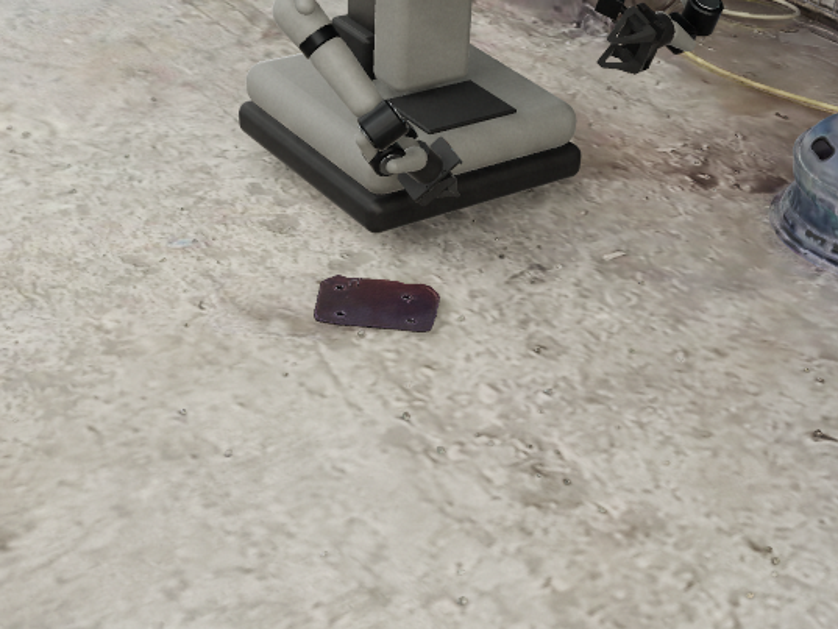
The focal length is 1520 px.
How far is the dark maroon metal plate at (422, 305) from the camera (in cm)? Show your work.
True size ≈ 20.4 cm
Edges: (317, 298), (436, 309)
Size in the image = sqrt((436 - 317)^2 + (309 - 298)^2) = 120 px
Distance = focal length * true size / size in the image = 1520 * 20.4 / 120 = 258.4 cm
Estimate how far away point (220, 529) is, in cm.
209.3
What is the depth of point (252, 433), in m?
2.278
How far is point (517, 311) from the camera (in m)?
2.636
